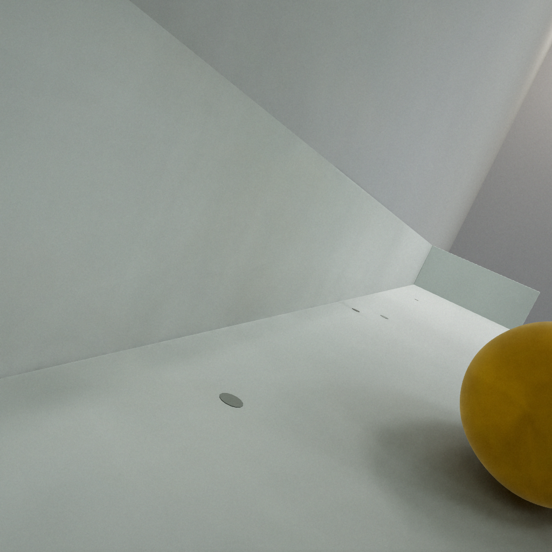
depth at the spot at <332, 355> - 22.9 cm
Euclidean distance the spot at <332, 355> to the spot at <108, 494> - 15.3 cm
the spot at <108, 494> distance from lens - 8.5 cm
range to the spot at <246, 122> - 14.6 cm
